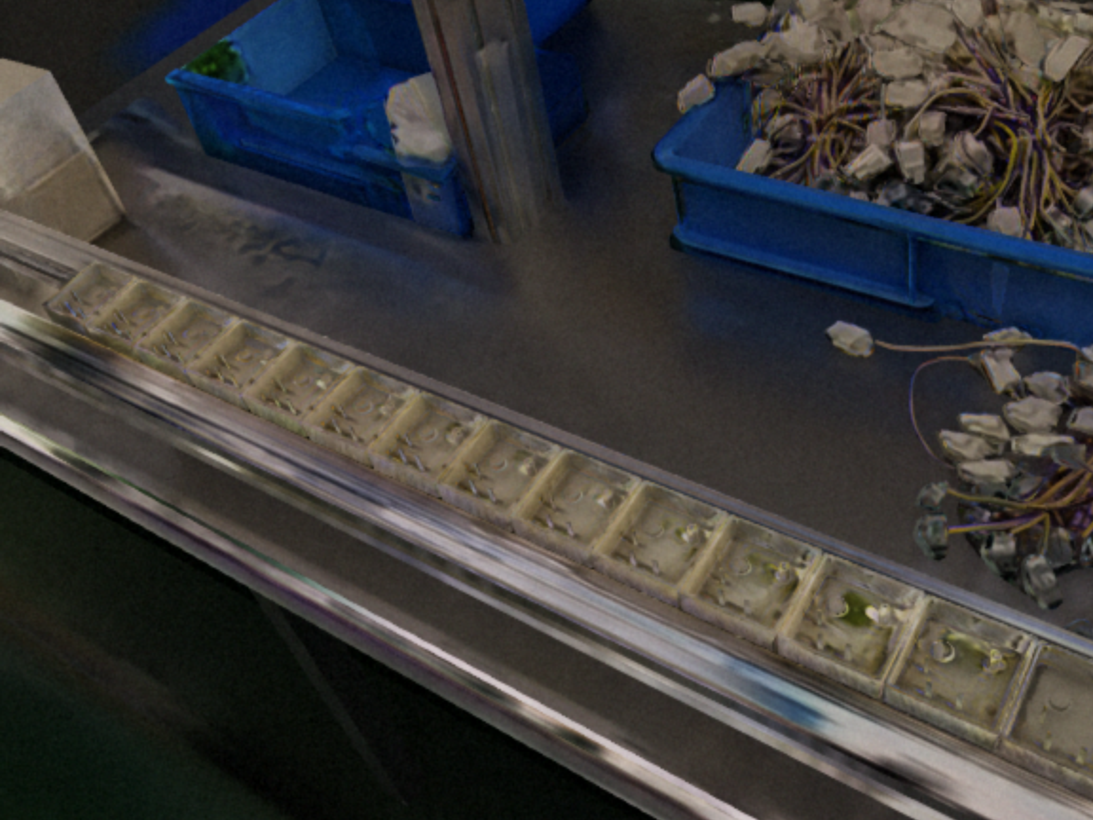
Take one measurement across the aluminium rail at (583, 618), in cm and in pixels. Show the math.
Physical span ≈ 4.1 cm
Edge pixels: (571, 645), (603, 575)
Span in the image = √((603 − 571)² + (645 − 575)²) = 77 px
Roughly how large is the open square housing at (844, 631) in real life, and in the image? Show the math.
Physical span ≈ 5.5 cm
Edge pixels: (826, 675), (870, 569)
Span in the image = √((870 − 826)² + (675 − 569)²) = 115 px
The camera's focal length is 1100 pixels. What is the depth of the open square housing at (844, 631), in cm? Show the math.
Depth = focal length × physical span ÷ span in the image = 1100 × 5.5 ÷ 115 = 52.6 cm
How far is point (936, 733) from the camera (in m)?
0.481
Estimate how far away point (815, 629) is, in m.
0.522
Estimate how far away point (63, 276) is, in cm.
83.1
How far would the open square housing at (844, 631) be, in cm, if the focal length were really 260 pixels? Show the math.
Depth = focal length × physical span ÷ span in the image = 260 × 5.5 ÷ 115 = 12.4 cm
